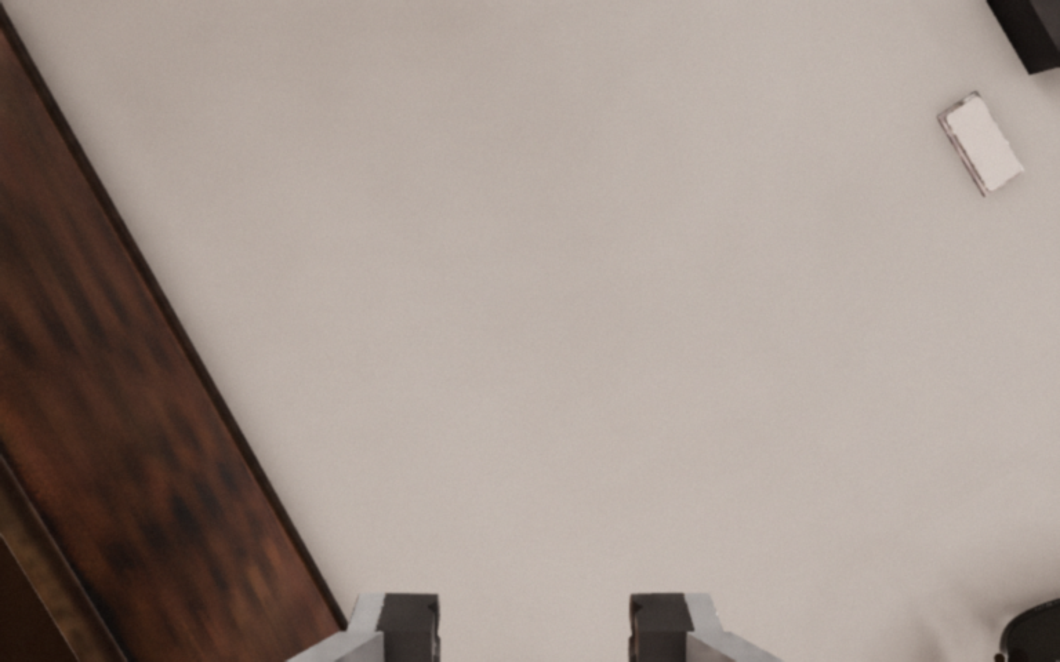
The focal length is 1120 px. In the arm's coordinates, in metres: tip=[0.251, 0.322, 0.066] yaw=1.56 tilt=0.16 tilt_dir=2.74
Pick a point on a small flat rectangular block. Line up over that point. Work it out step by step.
Small flat rectangular block: at (984, 152)
Where the gripper would land: (502, 451)
Error right in the picture ≈ 0.160 m
Error up in the picture ≈ 0.100 m
Picture right, in the arm's axes = (cos(yaw), sin(yaw)) = (cos(1.56), sin(1.56)) = (0.011, 1.000)
Picture up, in the arm's axes = (-sin(yaw), cos(yaw)) = (-1.000, 0.011)
Move = error right × picture right + error up × picture up = 0.160 × (0.011, 1.000) + 0.100 × (-1.000, 0.011) = (-0.098, 0.161) m
New position = tip + move = (0.251, 0.322) + (-0.098, 0.161) = (0.153, 0.483) m
Length of the move = √((-0.098)² + 0.161²) = 0.188 m
Lined up already (within 0.02 m)? 0.188 ≥ 0.02, so no
